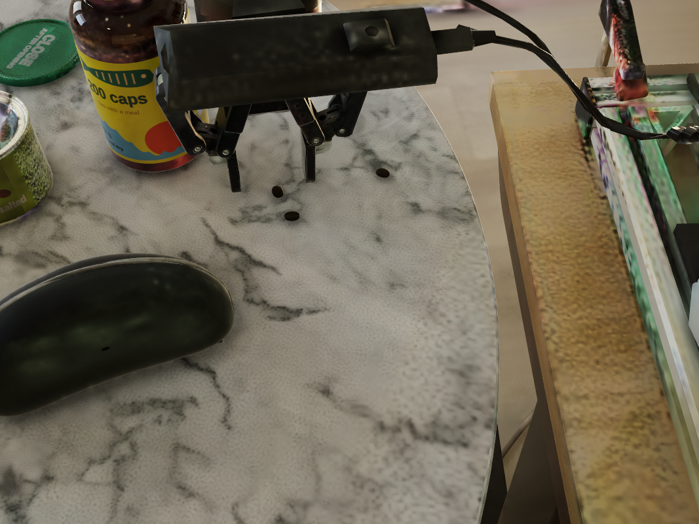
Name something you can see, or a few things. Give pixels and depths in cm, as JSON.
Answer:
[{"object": "black oval case", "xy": [37, 335], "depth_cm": 46.4}, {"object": "green lid", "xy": [21, 44], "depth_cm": 72.6}]

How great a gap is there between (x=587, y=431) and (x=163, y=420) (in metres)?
0.264

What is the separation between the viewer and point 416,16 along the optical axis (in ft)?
1.413

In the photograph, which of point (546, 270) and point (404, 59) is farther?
point (546, 270)

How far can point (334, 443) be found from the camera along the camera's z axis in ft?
1.624

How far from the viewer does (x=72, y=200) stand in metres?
0.619

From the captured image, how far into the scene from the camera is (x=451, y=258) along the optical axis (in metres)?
0.581

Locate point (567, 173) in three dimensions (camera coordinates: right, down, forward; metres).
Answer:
(0.173, -0.070, 0.669)

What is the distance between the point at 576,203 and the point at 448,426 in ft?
0.772

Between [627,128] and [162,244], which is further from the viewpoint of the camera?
[162,244]

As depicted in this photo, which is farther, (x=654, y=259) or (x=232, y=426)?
(x=654, y=259)

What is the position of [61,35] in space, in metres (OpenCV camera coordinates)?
(-0.254, -0.201, 0.733)

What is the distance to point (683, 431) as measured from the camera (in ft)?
1.682

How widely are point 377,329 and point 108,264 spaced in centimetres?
17.5

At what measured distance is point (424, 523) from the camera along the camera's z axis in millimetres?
465

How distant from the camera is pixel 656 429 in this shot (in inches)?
20.88

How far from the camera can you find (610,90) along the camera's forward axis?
26.87 inches

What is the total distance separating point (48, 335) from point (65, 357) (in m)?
0.017
